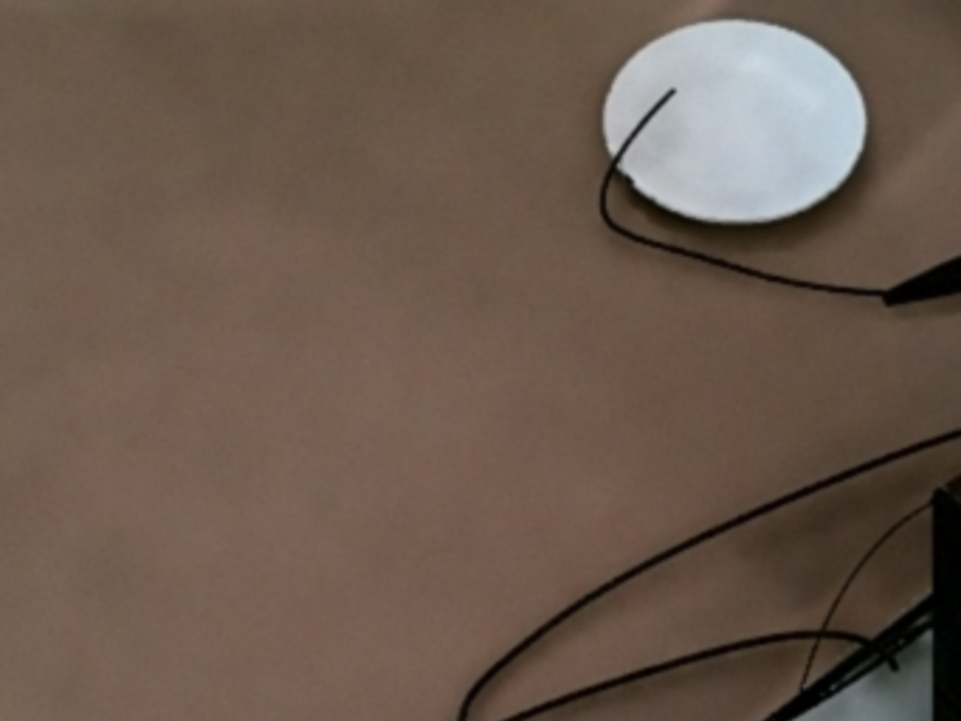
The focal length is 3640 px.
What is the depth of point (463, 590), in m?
1.812
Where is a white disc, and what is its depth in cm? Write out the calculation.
Location: (736, 150)
Endpoints: (603, 121), (864, 121)
Apparent size = 864 - 603 = 261 px
Real size: about 13.9 cm
Depth = focal length * real size / apparent size = 3640 * 13.9 / 261 = 193.9 cm
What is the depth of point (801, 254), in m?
1.916
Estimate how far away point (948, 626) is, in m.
1.690
